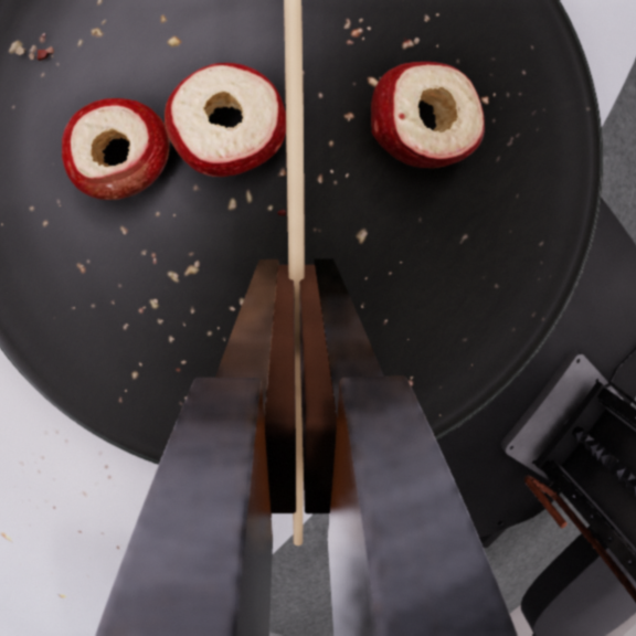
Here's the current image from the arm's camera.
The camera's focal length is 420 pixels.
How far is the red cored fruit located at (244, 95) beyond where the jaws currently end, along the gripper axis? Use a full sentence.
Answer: Projected onto the approach axis, the distance from the fingertips to the red cored fruit located at (244, 95) comes to 29 millimetres.
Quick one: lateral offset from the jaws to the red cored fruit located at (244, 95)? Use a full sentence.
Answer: The side offset from the fingertips to the red cored fruit located at (244, 95) works out to 12 millimetres to the left.
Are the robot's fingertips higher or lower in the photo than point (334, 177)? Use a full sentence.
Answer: The robot's fingertips are lower in the photo.
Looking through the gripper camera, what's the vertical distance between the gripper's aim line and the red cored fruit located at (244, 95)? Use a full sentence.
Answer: The tool-frame vertical offset from the gripper line to the red cored fruit located at (244, 95) comes out to 41 millimetres up.
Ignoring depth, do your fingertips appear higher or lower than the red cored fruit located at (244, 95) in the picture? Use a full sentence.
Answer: In the picture, the fingertips appear lower than the red cored fruit located at (244, 95).
